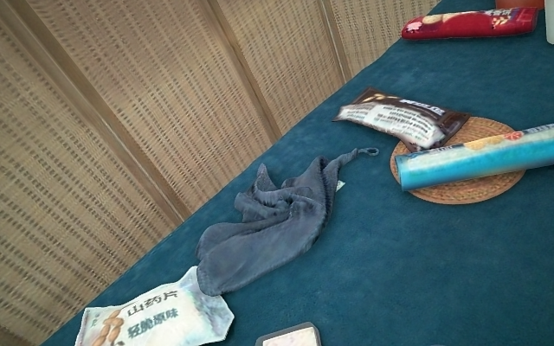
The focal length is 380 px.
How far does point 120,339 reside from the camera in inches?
16.08

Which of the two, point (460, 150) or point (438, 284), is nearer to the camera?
point (438, 284)

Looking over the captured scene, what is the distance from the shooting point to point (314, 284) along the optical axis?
421 millimetres

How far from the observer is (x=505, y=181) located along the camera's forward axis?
1.381ft

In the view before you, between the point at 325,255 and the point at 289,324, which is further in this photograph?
the point at 325,255

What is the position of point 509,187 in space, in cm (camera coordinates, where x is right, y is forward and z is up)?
(25.6, 41.5, -1.6)

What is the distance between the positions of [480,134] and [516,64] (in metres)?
0.169

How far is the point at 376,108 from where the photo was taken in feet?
1.866

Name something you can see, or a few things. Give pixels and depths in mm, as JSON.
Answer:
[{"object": "red snack packet", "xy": [457, 22], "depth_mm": 648}, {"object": "grey cloth", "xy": [244, 255], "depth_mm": 471}, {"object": "brown snack bag", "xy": [434, 128], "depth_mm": 498}, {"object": "plastic food wrap roll", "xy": [440, 169], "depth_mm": 424}]

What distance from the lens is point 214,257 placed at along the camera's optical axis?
1.563 feet

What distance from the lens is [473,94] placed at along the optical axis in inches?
21.70

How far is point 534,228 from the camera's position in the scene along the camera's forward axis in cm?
37.4

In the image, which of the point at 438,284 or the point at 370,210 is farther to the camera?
the point at 370,210

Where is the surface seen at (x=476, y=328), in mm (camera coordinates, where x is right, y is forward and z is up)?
(175, 330, -136)

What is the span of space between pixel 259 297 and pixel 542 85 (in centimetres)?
47.1

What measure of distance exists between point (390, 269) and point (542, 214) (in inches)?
6.33

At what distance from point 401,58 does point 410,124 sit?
0.242 metres

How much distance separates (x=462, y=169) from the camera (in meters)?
0.418
